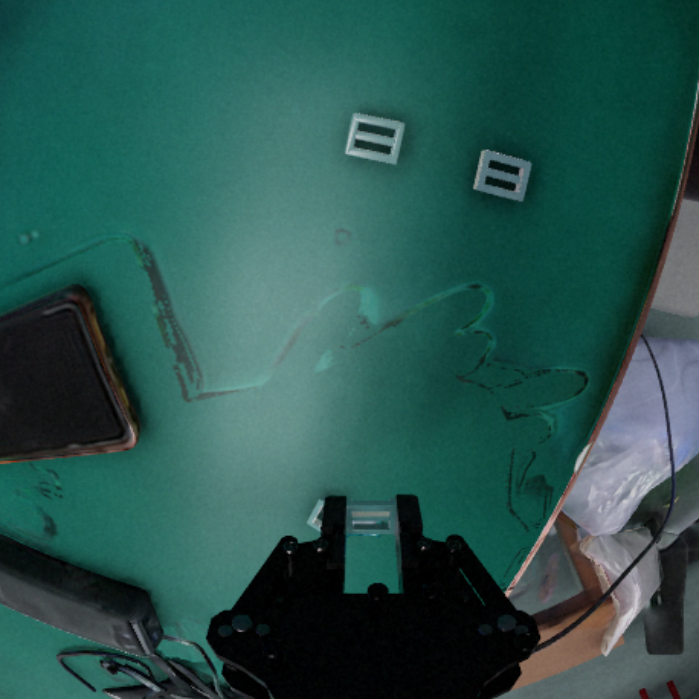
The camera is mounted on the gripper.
<question>Distance between the point at [29, 199] and the black power bank at [139, 623] please
Measure in inches.</question>
<answer>Looks like 10.7in.</answer>
<question>Need depth of the point at [629, 611] from the camera. Measure in inches.</question>
<answer>Close to 27.8in.</answer>
<question>What's the 3D distance the point at [623, 148] to the point at [585, 89], in inches?</question>
<answer>Around 1.2in, point to point.</answer>
